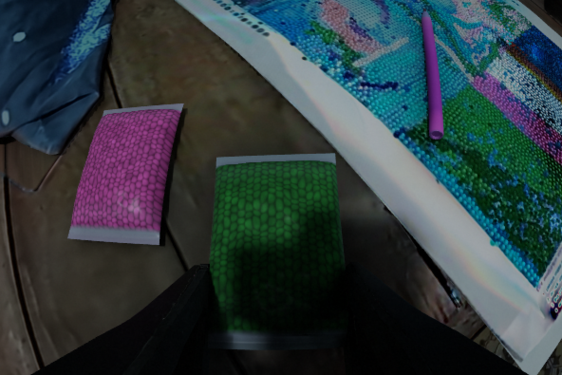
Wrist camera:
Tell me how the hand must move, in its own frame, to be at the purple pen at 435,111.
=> right by 76 millimetres, then up by 39 millimetres, then forward by 65 millimetres
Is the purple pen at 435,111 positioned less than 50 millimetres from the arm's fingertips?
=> no
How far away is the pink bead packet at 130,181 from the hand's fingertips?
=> about 69 millimetres
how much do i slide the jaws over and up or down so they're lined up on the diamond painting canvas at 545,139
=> right by 158 millimetres, then up by 32 millimetres
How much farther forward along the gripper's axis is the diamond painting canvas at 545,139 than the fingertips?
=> about 61 millimetres
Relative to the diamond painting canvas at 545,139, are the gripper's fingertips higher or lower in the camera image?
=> lower
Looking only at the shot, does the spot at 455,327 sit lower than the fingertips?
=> yes
